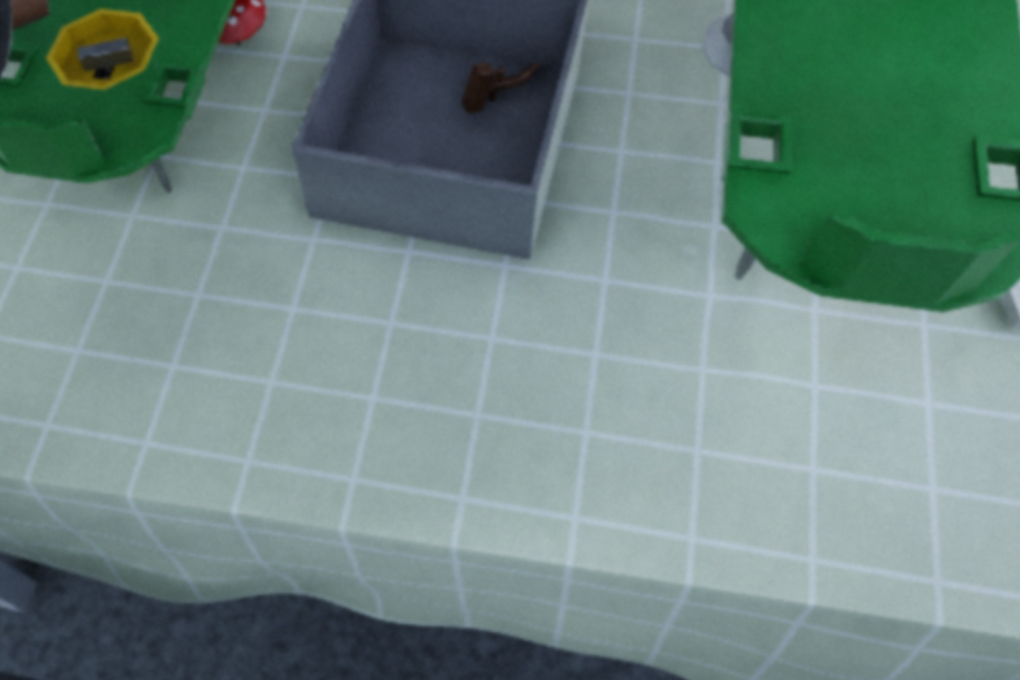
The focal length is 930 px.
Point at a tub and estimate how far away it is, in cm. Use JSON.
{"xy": [442, 156], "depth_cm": 46.6}
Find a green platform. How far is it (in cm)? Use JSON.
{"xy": [892, 121], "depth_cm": 34.3}
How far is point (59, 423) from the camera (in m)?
0.42
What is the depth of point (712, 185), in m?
0.46
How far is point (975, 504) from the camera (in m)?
0.38
